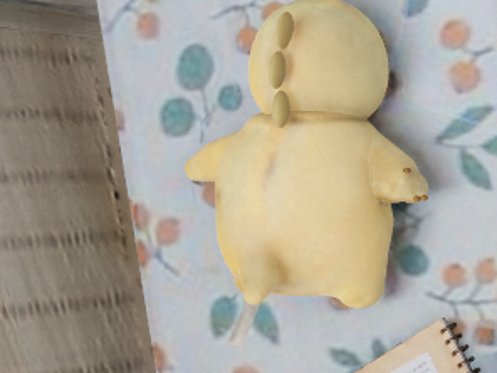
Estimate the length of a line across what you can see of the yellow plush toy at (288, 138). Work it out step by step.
Actual size ≈ 18.1 cm
Opposite edges: (256, 35), (339, 298)
Size in the image = √((339 - 256)² + (298 - 35)²) = 276 px
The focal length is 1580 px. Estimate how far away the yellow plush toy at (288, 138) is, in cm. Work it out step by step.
Depth = focal length · actual size / size in the image = 1580 · 18.1 / 276 = 103.6 cm
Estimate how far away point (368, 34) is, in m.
1.033
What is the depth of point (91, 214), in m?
1.468
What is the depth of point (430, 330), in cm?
104.3
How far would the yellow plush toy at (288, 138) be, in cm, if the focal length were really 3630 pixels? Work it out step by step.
Depth = focal length · actual size / size in the image = 3630 · 18.1 / 276 = 238.1 cm
